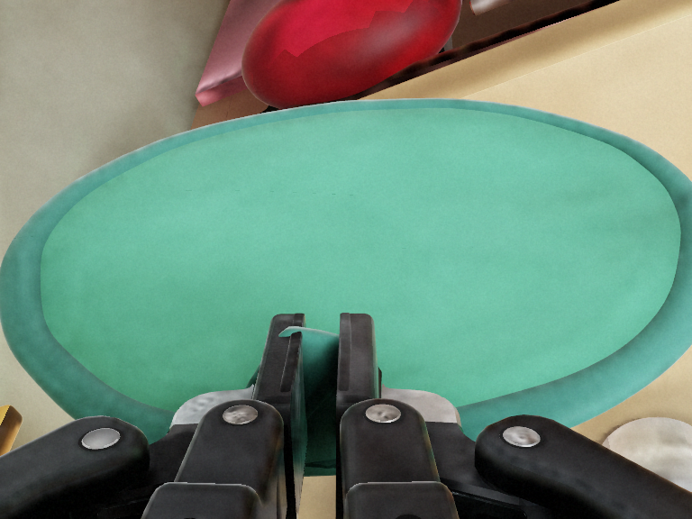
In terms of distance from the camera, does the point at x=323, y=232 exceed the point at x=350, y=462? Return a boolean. True
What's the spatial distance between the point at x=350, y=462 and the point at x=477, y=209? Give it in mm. About 147 mm
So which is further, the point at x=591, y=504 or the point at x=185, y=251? The point at x=185, y=251
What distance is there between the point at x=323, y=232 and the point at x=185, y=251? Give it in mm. About 38 mm
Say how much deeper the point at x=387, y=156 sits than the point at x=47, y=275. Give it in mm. About 52 mm
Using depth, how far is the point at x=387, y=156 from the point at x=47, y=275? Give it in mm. About 113 mm
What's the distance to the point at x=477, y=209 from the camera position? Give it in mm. About 240 mm
